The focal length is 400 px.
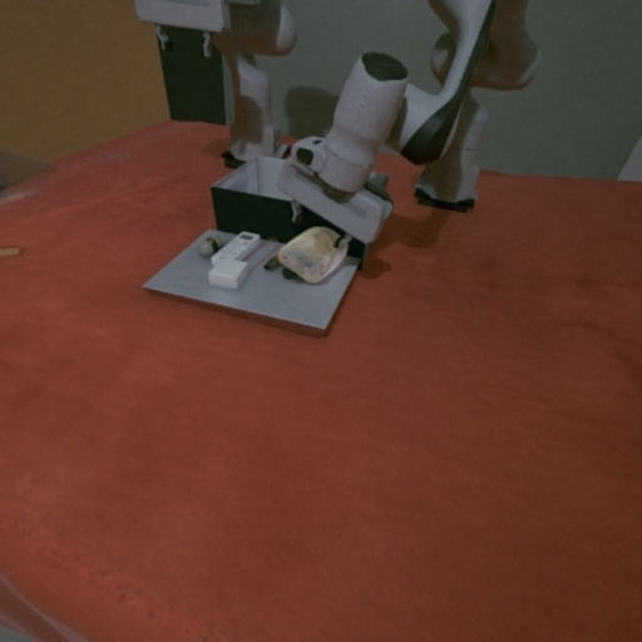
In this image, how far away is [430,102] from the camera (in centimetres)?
61.7

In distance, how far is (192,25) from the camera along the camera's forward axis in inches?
32.35

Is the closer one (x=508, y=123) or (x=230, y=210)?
(x=230, y=210)

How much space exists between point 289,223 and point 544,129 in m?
1.93

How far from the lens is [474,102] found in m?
1.03

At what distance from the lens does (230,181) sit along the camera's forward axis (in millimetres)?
922

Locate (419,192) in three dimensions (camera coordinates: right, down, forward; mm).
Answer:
(286, -373, 1171)

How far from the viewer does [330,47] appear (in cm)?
217.8

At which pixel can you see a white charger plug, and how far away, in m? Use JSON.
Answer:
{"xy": [231, 276], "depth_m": 0.720}

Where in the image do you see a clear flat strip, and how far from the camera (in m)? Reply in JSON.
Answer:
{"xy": [261, 250], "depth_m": 0.798}

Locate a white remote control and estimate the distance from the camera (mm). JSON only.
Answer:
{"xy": [231, 252], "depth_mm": 805}

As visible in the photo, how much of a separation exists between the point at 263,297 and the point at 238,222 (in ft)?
0.84

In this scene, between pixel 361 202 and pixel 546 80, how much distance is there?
76.98 inches

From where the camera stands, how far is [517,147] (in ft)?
7.18

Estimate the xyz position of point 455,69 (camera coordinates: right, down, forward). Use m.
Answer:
(0.206, -0.385, 0.617)

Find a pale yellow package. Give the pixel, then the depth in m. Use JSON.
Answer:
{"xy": [315, 242], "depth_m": 0.729}

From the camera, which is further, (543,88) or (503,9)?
(543,88)

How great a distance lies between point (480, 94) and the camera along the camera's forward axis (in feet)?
6.89

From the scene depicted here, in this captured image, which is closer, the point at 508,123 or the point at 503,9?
the point at 503,9

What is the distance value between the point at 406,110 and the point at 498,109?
1.87 metres

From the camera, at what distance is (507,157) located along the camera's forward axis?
7.324 ft
